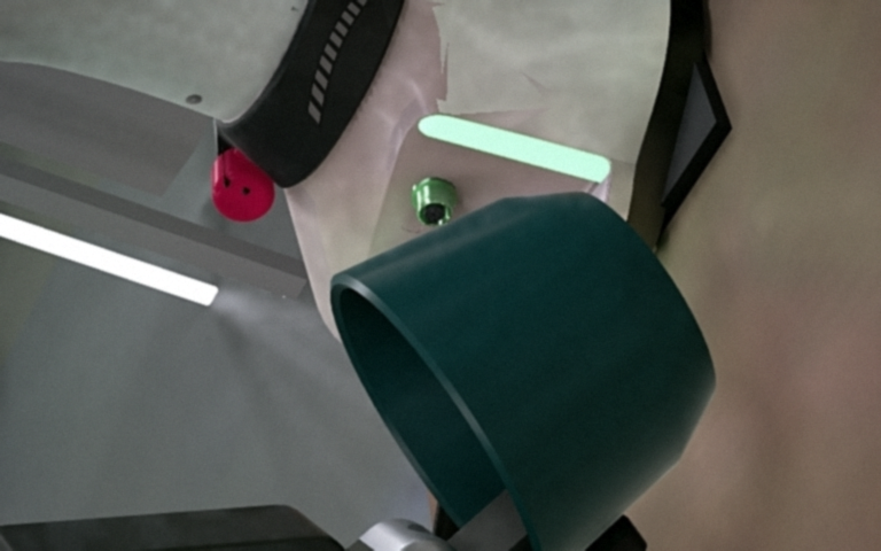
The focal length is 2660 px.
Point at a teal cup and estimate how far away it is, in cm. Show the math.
Pixel: (523, 348)
Edge pixels: (461, 216), (614, 522)
Size in pixels = √((614 - 461)² + (522 - 216)²) = 342 px
Actual size ≈ 5.8 cm
Depth = focal length × actual size / size in pixels = 2660 × 5.8 / 342 = 45.1 cm
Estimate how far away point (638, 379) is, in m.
0.441
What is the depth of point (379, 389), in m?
0.487
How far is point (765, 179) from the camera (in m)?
0.966
